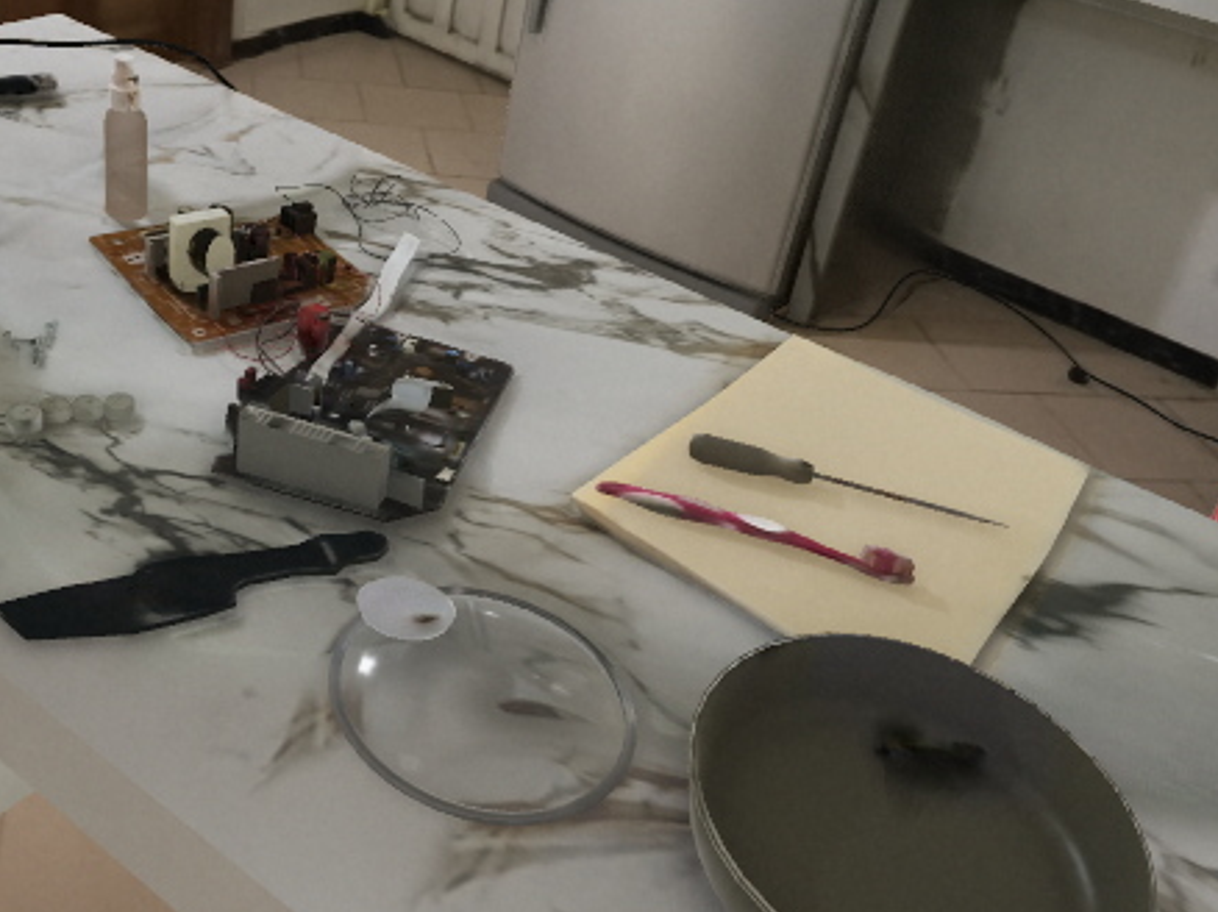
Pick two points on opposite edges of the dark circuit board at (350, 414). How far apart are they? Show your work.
Physical size ≈ 14.7 cm
Opposite edges: (236, 379), (469, 452)
Size in pixels = √((469 − 236)² + (452 − 379)²) = 244 px
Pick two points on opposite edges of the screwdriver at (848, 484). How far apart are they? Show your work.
Physical size ≈ 19.8 cm
Opposite edges: (689, 444), (1003, 523)
Size in pixels = √((1003 − 689)² + (523 − 444)²) = 324 px
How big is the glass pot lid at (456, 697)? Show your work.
Physical size ≈ 15.2 cm
Opposite edges: (332, 656), (633, 756)
Size in pixels = √((633 − 332)² + (756 − 656)²) = 317 px
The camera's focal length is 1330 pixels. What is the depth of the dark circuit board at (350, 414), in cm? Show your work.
Distance from the camera = focal length × physical size / size in pixels = 1330 × 14.7 / 244 = 80.1 cm
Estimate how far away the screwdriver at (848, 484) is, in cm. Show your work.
Distance from the camera = focal length × physical size / size in pixels = 1330 × 19.8 / 324 = 81.3 cm
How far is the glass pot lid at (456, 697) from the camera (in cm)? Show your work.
Distance from the camera = focal length × physical size / size in pixels = 1330 × 15.2 / 317 = 63.8 cm
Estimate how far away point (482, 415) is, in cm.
84.7
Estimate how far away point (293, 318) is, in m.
0.917
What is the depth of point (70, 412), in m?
0.793
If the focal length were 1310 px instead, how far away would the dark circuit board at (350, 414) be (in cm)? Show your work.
Distance from the camera = focal length × physical size / size in pixels = 1310 × 14.7 / 244 = 78.9 cm
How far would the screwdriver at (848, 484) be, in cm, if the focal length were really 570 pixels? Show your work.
Distance from the camera = focal length × physical size / size in pixels = 570 × 19.8 / 324 = 34.8 cm
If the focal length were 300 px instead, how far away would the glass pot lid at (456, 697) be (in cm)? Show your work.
Distance from the camera = focal length × physical size / size in pixels = 300 × 15.2 / 317 = 14.4 cm
